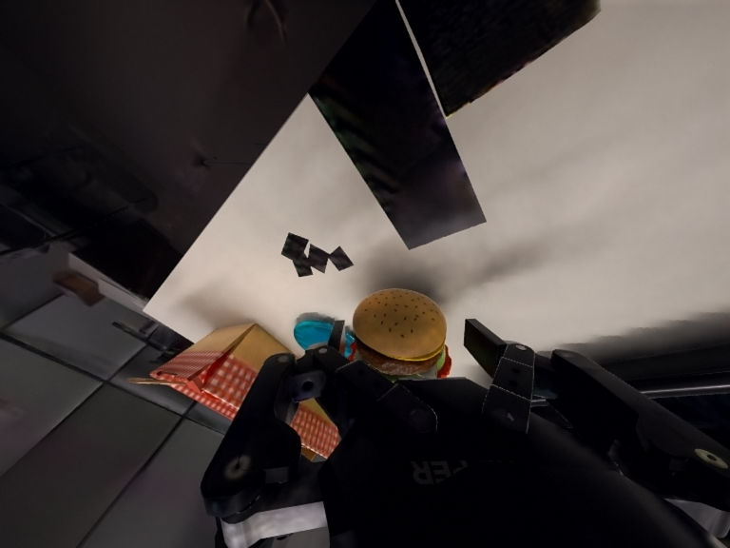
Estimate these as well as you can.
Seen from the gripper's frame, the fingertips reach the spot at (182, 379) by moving 0.232 m to the left, 0.093 m down and 0.061 m forward.
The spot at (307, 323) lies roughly 0.133 m from the fingertips.
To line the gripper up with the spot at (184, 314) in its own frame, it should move 0.359 m to the left and 0.083 m down.
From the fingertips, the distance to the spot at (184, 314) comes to 0.432 m.
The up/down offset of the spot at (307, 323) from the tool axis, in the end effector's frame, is 0.038 m down.
